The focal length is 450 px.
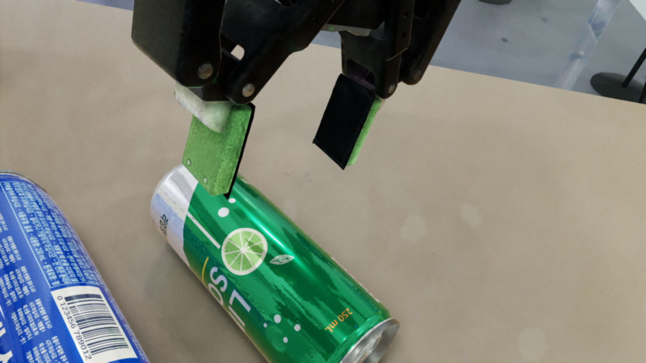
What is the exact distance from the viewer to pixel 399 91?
39.4 centimetres

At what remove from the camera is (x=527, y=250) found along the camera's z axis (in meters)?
0.277

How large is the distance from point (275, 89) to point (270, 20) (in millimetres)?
242

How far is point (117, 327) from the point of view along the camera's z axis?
175 mm

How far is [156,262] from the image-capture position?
0.810 ft

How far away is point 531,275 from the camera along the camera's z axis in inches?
10.37

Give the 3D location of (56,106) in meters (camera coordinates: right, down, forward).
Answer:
(-0.200, -0.056, 0.336)

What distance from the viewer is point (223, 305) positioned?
0.205 m

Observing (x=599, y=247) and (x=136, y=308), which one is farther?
(x=599, y=247)

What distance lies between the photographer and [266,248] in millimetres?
195

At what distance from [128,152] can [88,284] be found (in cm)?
14.2

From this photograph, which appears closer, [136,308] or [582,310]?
[136,308]

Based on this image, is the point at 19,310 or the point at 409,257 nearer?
the point at 19,310

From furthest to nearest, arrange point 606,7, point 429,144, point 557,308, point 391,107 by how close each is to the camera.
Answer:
point 606,7, point 391,107, point 429,144, point 557,308

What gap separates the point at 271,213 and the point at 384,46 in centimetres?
9.1

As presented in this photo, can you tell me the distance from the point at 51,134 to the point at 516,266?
320 millimetres

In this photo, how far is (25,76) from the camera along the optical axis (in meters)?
0.359

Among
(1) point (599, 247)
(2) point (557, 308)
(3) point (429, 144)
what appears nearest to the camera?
(2) point (557, 308)

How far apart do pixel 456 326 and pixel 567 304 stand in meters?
0.069

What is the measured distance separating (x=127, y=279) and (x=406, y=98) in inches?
10.30

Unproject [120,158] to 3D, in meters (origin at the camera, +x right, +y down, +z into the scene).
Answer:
(-0.137, -0.016, 0.303)

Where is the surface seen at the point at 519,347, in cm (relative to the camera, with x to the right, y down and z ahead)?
(10.1, 8.5, 23.0)

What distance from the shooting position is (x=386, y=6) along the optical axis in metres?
0.169
